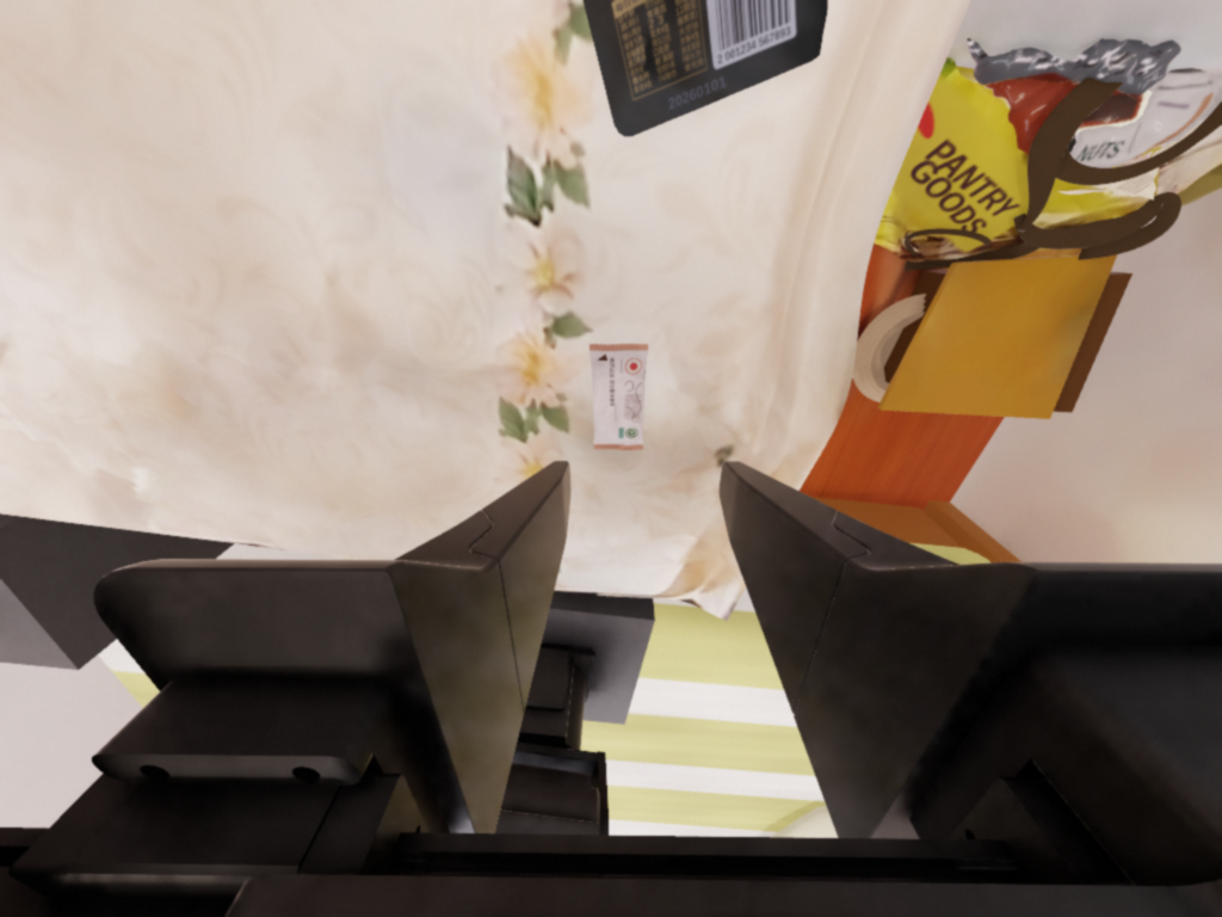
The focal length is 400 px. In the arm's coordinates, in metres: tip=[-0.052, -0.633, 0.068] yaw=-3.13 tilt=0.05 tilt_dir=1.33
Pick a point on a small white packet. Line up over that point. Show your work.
Small white packet: at (615, 404)
Where the gripper would land: (635, 375)
Gap right in the image ~ -0.009 m
Gap up in the image ~ -0.015 m
Image right, in the arm's axes = (cos(yaw), sin(yaw)) = (cos(-3.13), sin(-3.13)) = (-1.000, -0.012)
Image up, in the arm's axes = (-sin(yaw), cos(yaw)) = (0.012, -1.000)
Move = gap right * image right + gap up * image up = -0.009 * (-1.000, -0.012) + (-0.015) * (0.012, -1.000) = (0.009, 0.015) m
New position = tip + move = (-0.052, -0.633) + (0.009, 0.015) = (-0.043, -0.618) m
Distance to move = sqrt(0.009**2 + 0.015**2) = 0.017 m
Already lined up (within 0.02 m)? 0.017 < 0.02, so yes
